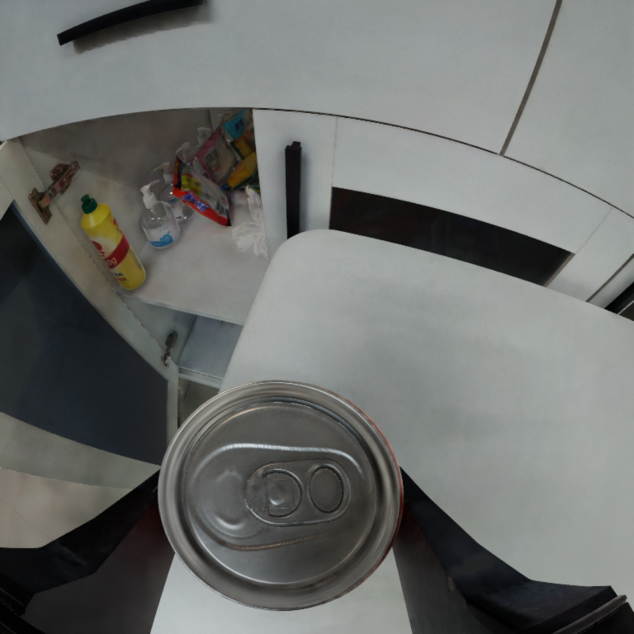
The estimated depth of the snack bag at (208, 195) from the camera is 644 millimetres.
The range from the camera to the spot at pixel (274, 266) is 277 millimetres.
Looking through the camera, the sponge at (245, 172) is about 688 millimetres away.
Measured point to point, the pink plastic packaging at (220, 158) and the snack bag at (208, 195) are 143 millimetres apart.
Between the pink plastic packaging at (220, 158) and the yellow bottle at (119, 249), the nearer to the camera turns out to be the yellow bottle.
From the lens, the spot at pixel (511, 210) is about 240 millimetres away.
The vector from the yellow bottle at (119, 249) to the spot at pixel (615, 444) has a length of 766 millimetres.
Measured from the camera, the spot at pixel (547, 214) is 229 millimetres away.
